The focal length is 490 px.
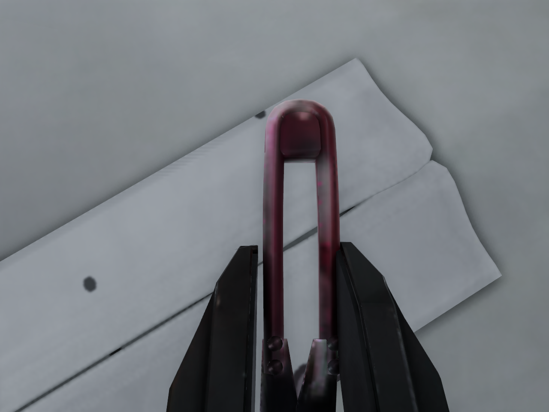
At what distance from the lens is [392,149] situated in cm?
18.2

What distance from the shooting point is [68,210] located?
18.5 centimetres

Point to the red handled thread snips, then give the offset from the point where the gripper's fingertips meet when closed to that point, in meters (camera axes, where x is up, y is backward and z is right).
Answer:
(285, 128), offset (0.032, 0.002, -0.004)

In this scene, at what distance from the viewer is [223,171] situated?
182 mm

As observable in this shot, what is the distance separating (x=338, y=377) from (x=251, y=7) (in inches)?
5.82

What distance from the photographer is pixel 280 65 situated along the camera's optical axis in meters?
0.195

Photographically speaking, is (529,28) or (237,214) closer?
(237,214)

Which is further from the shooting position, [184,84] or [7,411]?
[184,84]

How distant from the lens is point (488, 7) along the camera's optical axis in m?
0.201

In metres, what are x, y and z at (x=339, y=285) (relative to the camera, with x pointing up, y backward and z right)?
(-0.019, -0.118, 0.016)

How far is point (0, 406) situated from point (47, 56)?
0.426ft

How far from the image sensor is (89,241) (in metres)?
0.177

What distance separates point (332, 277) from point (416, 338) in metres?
0.028

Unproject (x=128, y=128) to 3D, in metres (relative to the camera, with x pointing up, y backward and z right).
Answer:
(0.030, -0.190, -0.057)

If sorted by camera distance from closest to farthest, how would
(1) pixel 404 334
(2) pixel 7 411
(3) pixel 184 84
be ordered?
(1) pixel 404 334 → (2) pixel 7 411 → (3) pixel 184 84

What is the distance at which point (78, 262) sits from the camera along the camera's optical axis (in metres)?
0.175

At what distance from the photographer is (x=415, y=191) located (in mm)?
180

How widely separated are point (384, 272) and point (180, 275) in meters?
0.073
